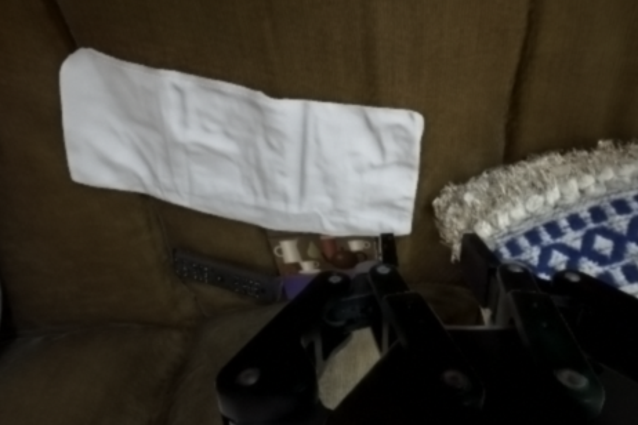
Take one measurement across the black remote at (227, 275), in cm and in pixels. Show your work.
Actual size ≈ 17.6 cm
Edge pixels: (172, 260), (281, 291)
Size in the image = √((281 − 172)² + (291 − 260)²) = 113 px
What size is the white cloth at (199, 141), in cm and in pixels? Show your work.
Actual size ≈ 45.4 cm
Edge pixels: (62, 115), (416, 184)
Size in the image = √((416 − 62)² + (184 − 115)²) = 361 px
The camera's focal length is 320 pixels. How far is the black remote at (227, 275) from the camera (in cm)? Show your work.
Distance from the camera = focal length × actual size ÷ size in the image = 320 × 17.6 ÷ 113 = 49.8 cm
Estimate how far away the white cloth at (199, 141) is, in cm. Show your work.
Distance from the camera = focal length × actual size ÷ size in the image = 320 × 45.4 ÷ 361 = 40.2 cm
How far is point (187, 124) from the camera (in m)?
0.40
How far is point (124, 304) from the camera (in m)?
0.55
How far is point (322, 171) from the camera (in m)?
0.40
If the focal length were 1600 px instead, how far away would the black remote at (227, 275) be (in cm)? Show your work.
Distance from the camera = focal length × actual size ÷ size in the image = 1600 × 17.6 ÷ 113 = 249.2 cm
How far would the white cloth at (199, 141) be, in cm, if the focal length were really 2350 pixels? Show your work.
Distance from the camera = focal length × actual size ÷ size in the image = 2350 × 45.4 ÷ 361 = 295.5 cm
